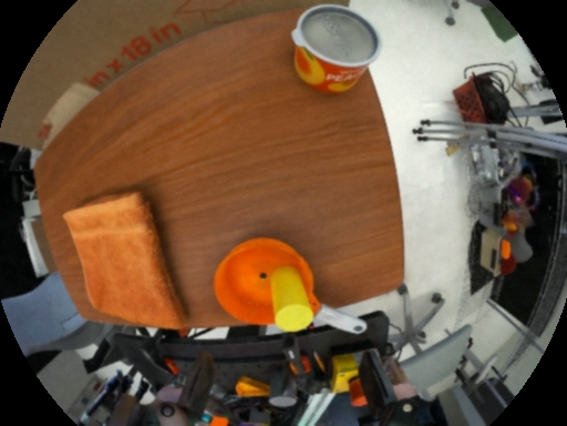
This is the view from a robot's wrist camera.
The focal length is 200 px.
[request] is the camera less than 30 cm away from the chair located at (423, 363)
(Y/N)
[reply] N
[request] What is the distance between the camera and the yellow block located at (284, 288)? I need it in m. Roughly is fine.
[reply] Approximately 0.16 m.
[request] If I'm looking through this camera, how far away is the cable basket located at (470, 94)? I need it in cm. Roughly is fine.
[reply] About 65 cm.
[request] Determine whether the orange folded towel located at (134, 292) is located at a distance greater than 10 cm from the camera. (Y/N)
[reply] Y
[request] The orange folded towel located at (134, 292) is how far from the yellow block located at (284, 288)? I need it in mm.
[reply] Approximately 188 mm.
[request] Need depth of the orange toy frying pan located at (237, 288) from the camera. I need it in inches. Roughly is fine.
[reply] I'd say 8 in.
